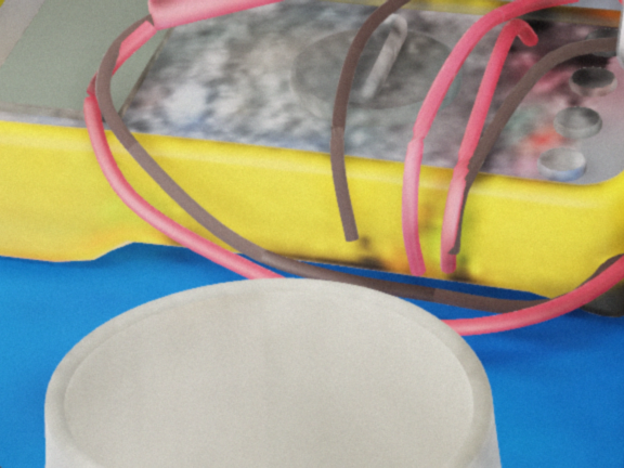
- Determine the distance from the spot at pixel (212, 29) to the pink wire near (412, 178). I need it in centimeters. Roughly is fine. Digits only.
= 9
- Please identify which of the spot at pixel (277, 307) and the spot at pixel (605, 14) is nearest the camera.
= spot at pixel (277, 307)
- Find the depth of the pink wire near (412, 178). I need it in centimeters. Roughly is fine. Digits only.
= 71
